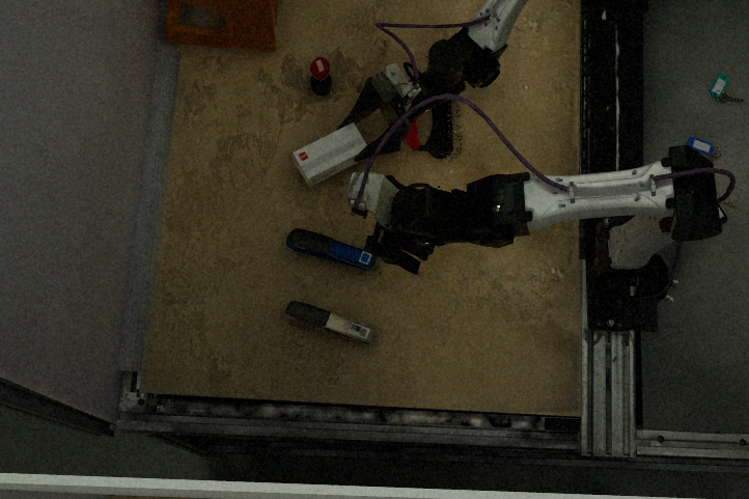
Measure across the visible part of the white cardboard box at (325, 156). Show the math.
Actual span: about 11.7 cm
Edge pixels: (298, 170), (362, 138)
Apparent span = sqrt((362 - 298)^2 + (170 - 138)^2) = 72 px
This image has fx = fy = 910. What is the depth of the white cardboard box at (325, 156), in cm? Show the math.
Distance from the camera = focal length * actual span / apparent span = 910 * 11.7 / 72 = 147.9 cm
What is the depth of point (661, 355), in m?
1.519
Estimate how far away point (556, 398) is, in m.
1.486
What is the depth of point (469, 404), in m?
1.470
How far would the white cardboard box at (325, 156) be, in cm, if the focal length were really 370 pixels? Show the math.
Distance from the camera = focal length * actual span / apparent span = 370 * 11.7 / 72 = 60.1 cm
